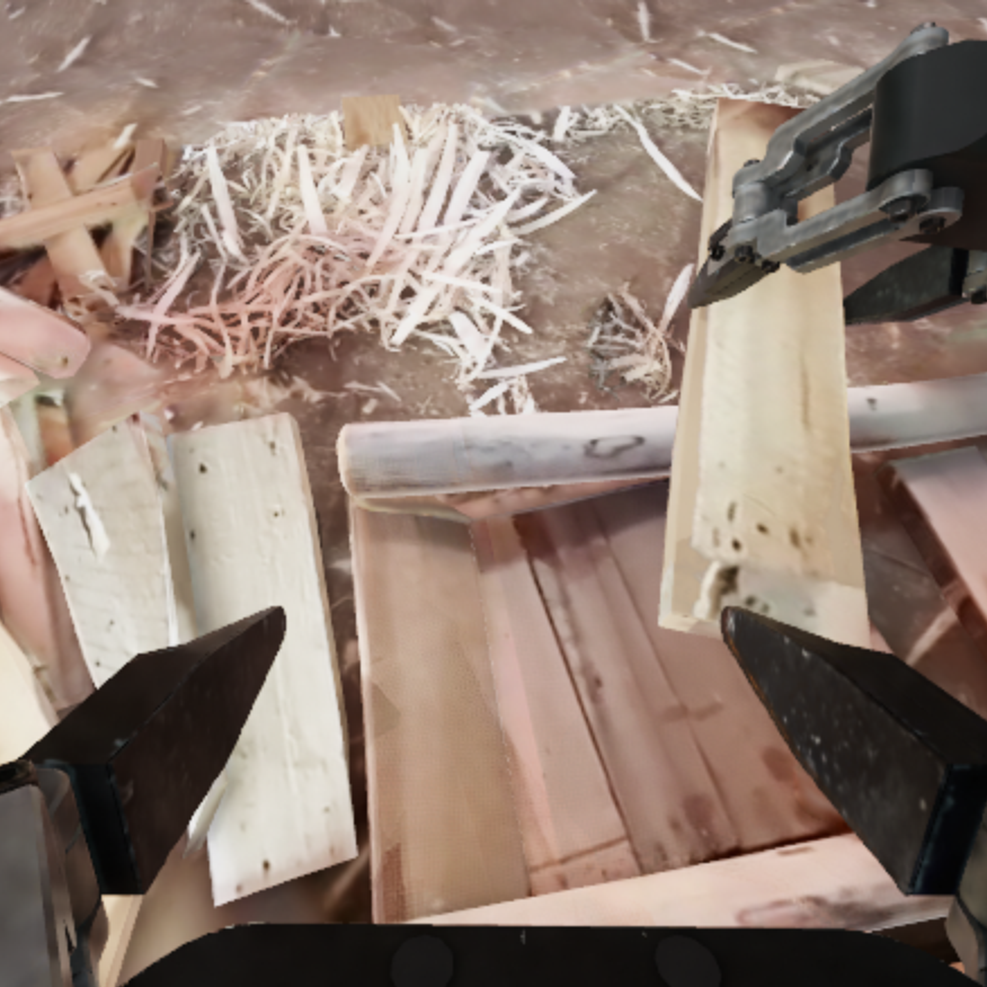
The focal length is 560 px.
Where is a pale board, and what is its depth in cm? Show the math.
Location: (303, 830)
Endpoints: (239, 421), (287, 880)
Span in pixels = √((287 - 239)² + (880 - 421)²) = 462 px
True span ≈ 24.3 cm
Depth = focal length · true span / span in pixels = 560 · 24.3 / 462 = 29.5 cm
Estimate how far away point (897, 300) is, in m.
0.215
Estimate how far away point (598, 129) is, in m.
0.600
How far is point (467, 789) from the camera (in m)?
0.283
